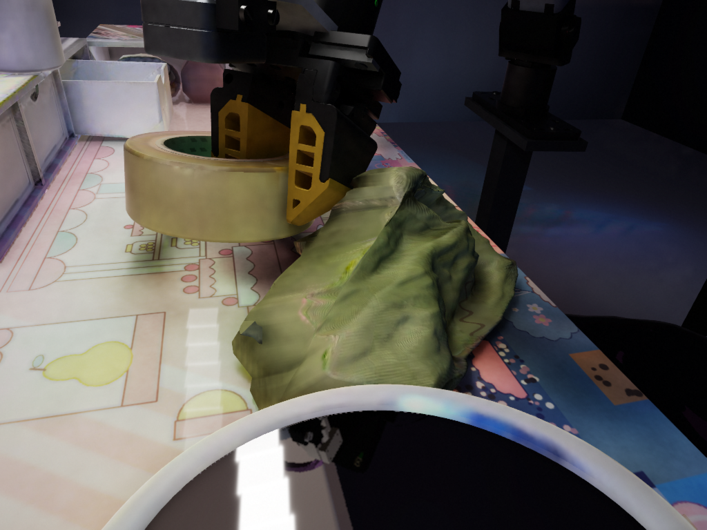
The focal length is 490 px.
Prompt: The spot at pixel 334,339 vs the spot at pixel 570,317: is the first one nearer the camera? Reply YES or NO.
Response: YES

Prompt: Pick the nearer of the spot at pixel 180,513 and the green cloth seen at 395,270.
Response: spot at pixel 180,513

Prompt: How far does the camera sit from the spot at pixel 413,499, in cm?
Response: 14.3

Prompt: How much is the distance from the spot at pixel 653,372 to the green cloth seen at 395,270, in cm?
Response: 53.3

